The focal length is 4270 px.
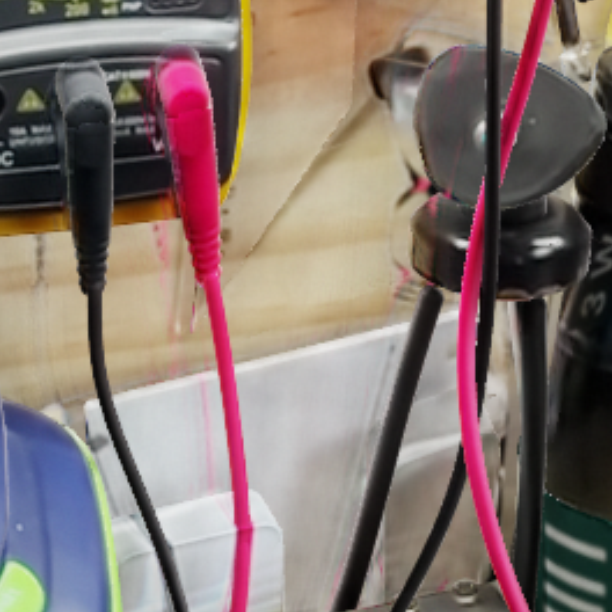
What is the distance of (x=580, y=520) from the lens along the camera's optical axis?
85.0 cm

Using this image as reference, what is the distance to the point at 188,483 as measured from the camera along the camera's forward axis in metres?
0.884

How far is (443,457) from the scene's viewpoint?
0.879m

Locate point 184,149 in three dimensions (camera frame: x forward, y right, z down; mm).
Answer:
(814, -23, -30)

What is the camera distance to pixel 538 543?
2.823 ft

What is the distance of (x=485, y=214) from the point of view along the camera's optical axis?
2.493 feet

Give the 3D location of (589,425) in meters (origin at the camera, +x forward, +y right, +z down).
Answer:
(0.870, 0.058, 0.024)

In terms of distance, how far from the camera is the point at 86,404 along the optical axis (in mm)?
868

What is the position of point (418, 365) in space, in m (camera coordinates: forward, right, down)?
(0.855, 0.023, 0.012)

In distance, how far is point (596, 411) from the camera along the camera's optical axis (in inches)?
34.20

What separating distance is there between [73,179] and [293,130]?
0.072 m

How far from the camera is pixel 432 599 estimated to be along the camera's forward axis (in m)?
0.865

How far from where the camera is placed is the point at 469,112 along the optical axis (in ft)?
2.677

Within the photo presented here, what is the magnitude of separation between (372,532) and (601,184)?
0.285 ft
